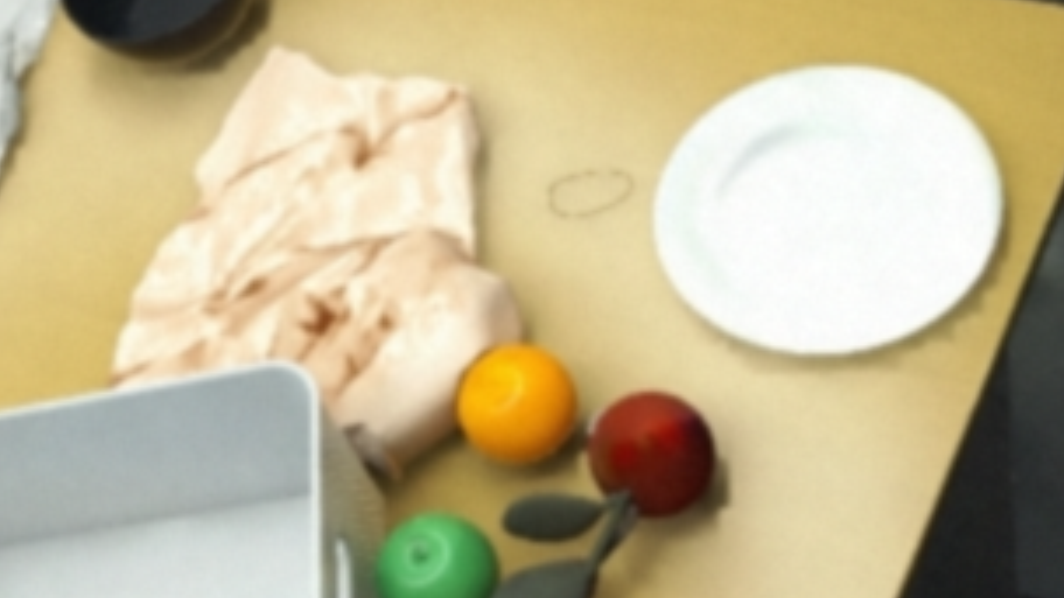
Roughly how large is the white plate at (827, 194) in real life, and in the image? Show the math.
Actual size ≈ 22.7 cm
Edge pixels: (654, 209), (1001, 209)
Apparent size = 1001 - 654 = 347 px
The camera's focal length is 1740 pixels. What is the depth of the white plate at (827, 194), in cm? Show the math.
Distance = focal length · actual size / apparent size = 1740 · 22.7 / 347 = 113.8 cm
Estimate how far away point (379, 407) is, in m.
1.143
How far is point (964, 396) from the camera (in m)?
1.090
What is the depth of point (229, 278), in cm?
127.6
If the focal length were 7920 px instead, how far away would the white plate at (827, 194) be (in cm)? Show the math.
Distance = focal length · actual size / apparent size = 7920 · 22.7 / 347 = 518.1 cm
